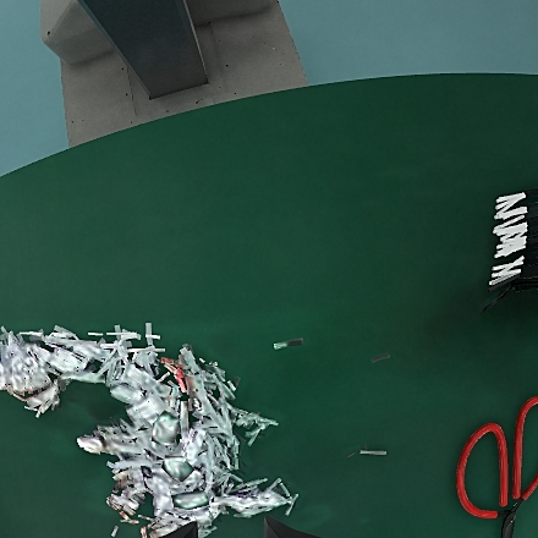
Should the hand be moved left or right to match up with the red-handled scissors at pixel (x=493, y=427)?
right
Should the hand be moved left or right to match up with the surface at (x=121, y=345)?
left
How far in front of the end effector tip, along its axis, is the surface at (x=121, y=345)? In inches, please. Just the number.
1.0
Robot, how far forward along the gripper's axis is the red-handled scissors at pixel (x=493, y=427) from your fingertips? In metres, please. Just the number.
0.020
